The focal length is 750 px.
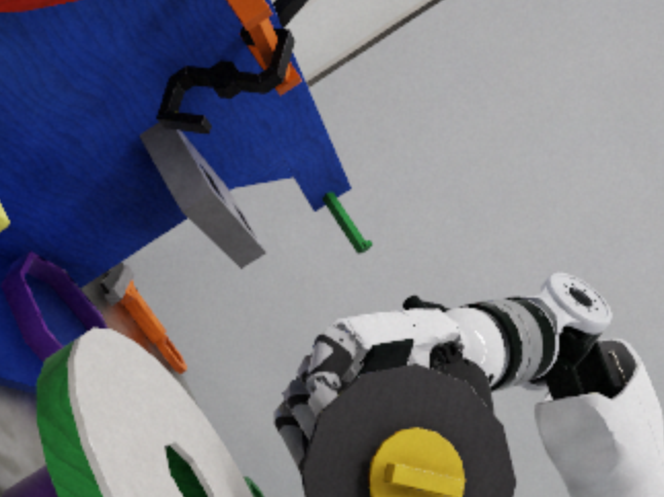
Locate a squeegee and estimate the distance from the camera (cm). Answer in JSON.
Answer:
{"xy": [124, 294], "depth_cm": 54.0}

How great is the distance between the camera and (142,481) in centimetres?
23.5

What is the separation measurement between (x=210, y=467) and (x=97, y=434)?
93mm

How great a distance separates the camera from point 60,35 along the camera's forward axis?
0.988 feet

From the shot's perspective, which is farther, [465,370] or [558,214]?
[558,214]

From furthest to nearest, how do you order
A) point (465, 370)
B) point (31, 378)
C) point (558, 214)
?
point (558, 214) → point (465, 370) → point (31, 378)

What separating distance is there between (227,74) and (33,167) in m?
0.108

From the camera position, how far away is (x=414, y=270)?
3.402ft

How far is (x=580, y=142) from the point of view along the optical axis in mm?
1050

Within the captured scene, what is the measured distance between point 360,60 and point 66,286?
81.8 centimetres

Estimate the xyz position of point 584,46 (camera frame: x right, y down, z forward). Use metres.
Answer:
(0.355, -0.283, 1.096)

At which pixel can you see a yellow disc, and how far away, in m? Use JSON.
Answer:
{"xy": [426, 493], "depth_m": 0.299}

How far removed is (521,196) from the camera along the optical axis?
41.02 inches

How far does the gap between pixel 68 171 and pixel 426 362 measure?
0.212 m

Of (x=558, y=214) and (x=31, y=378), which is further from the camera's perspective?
(x=558, y=214)

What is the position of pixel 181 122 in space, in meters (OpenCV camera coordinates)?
(-0.064, -0.053, 0.318)

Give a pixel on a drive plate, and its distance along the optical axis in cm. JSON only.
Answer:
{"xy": [482, 442], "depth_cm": 31.7}

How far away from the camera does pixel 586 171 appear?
40.75 inches

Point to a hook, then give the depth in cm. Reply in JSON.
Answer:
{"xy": [225, 72], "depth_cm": 32.1}

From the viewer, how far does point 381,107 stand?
113.0 centimetres

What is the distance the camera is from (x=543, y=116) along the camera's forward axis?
1074 mm
